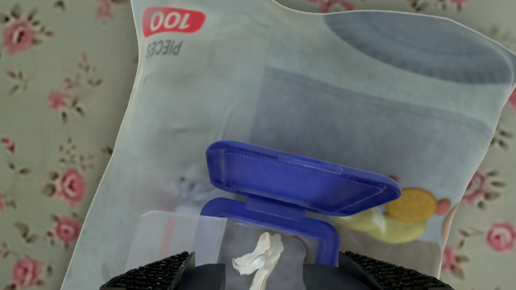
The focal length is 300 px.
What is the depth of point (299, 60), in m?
0.133
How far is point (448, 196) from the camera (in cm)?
13.4
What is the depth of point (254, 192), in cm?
14.8
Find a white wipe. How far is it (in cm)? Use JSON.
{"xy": [260, 256], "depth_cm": 15.2}
